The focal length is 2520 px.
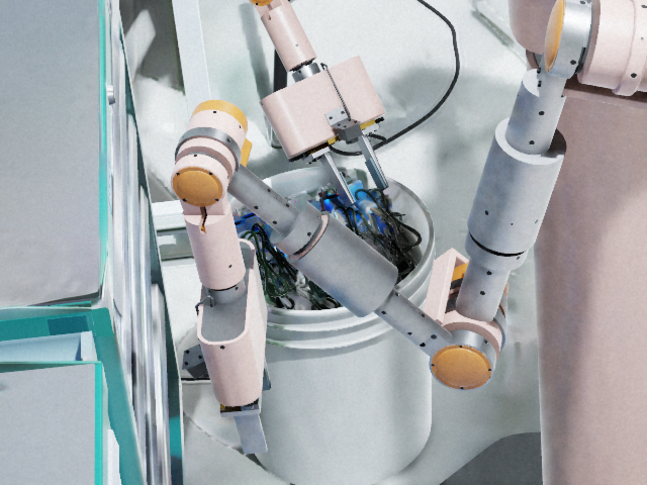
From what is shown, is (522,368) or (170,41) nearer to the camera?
(522,368)

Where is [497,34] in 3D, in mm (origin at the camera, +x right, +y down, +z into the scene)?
(283, -337, 4094)

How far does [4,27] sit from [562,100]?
70.6 centimetres

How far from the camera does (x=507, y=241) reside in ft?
7.584

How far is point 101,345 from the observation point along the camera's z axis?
2332mm

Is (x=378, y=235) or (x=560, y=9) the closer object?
(x=560, y=9)

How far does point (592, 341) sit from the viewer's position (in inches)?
110.91

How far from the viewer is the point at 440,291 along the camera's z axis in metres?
2.421

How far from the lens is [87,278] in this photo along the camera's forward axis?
232.7cm

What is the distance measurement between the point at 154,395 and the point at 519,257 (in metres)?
0.588

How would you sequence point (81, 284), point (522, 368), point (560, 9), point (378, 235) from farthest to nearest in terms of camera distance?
point (522, 368)
point (378, 235)
point (81, 284)
point (560, 9)

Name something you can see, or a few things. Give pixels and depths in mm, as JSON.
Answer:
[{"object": "blue adapter", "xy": [369, 207], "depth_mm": 3228}]

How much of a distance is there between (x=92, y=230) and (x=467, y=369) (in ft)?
1.242

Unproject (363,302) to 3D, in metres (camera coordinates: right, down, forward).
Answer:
(0.037, 0.056, 2.337)

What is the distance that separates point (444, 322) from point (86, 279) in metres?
0.346

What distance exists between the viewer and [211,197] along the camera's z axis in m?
2.264

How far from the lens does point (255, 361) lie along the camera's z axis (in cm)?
233.2

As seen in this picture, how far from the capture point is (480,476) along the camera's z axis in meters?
3.300
